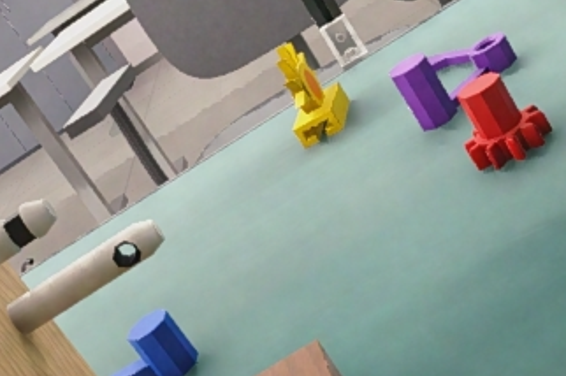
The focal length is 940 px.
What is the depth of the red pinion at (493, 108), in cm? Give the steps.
Real span ~ 3.8 cm
Endpoints: (478, 77), (519, 159)
Span in the image = sqrt((519 - 478)**2 + (159 - 77)**2) = 92 px
Distance from the camera = focal length * real span / span in the image = 940 * 3.8 / 92 = 38.8 cm
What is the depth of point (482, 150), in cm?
38.6
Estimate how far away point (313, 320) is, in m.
0.37
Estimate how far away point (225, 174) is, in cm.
60.9
